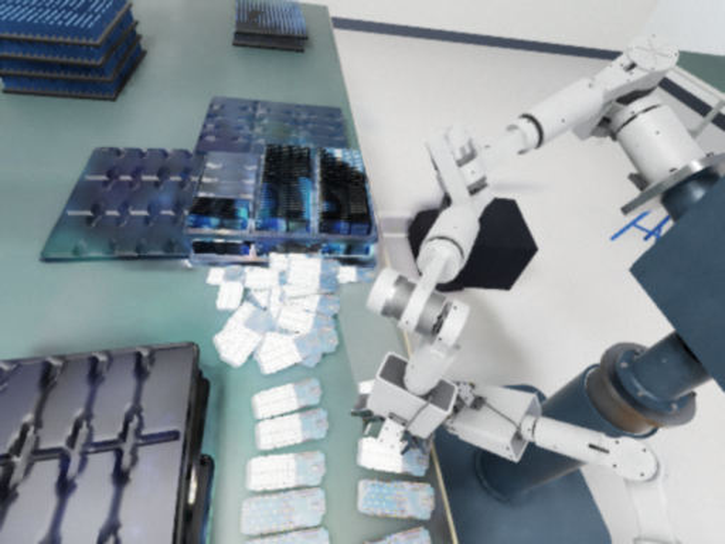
Q: How far away does the full black tray located at (313, 199) sit from the point where this was shot?
A: Roughly 0.955 m.
Q: Please tell me the depth of the white dotted rectangle located at (286, 424) as seen from the camera.
A: Approximately 0.642 m.
Q: Let me know the depth of the surface at (213, 264).
A: About 0.853 m.
Q: Depth of the surface at (619, 350) from the viewer?
A: It's roughly 0.718 m from the lens.
Q: The surface at (678, 296) and the surface at (71, 490): which of them is farther from the lens?
A: The surface at (678, 296), I'd say.
Q: From the camera, how far is the surface at (261, 514)?
A: 0.554 m, roughly.
Q: Which is at less depth: the surface at (520, 417) or the surface at (476, 513)?
A: It's the surface at (520, 417).
